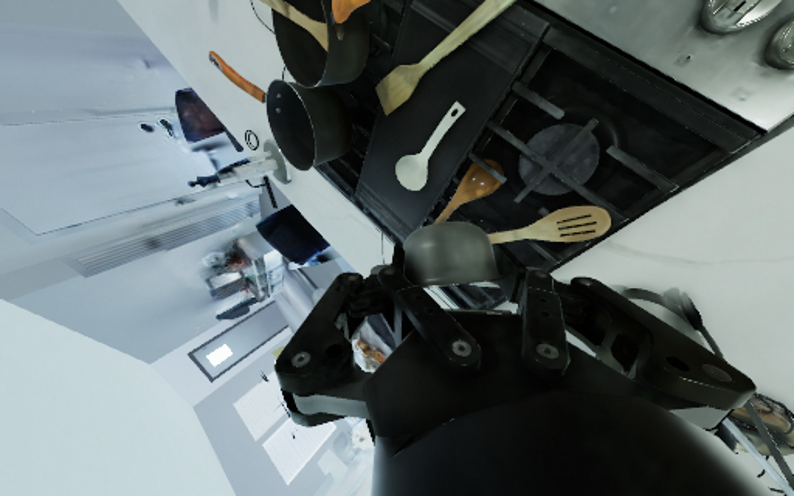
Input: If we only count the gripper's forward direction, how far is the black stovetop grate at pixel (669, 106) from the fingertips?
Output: 17.3 centimeters
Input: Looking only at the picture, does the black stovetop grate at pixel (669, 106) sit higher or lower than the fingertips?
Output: higher
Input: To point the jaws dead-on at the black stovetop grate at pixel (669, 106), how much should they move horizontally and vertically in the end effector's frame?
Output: right: 27.6 centimeters and up: 11.0 centimeters
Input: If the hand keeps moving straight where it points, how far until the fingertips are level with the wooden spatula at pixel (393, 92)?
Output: 41.6 centimeters
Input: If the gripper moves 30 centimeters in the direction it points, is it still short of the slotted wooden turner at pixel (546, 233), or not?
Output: no
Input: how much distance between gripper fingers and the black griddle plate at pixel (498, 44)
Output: 37.6 centimeters
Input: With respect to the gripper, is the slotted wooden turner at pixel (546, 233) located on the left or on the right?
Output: right
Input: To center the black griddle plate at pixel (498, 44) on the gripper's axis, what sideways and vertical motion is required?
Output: right: 10.7 centimeters and up: 20.4 centimeters
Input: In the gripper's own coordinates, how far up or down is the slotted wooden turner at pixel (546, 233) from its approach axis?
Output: down: 7.7 centimeters
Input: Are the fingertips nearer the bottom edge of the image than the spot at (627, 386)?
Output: no
